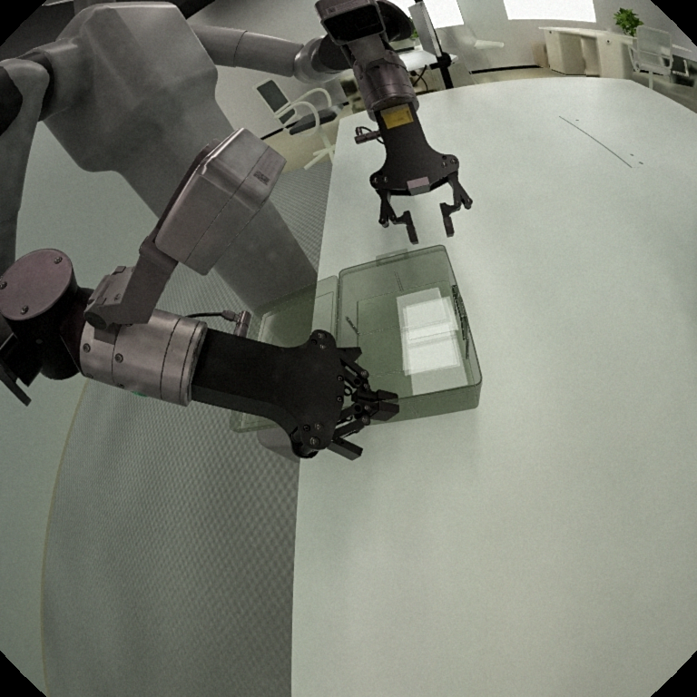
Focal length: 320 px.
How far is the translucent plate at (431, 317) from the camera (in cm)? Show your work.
True span ≈ 4.8 cm
Edge pixels: (406, 323), (454, 312)
Span in pixels = √((454 - 406)² + (323 - 312)²) = 49 px
Distance from the camera = focal length · true span / span in pixels = 320 · 4.8 / 49 = 31.3 cm
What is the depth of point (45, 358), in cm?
14.1
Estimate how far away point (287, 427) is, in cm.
20.1
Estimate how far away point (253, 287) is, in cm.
57.2
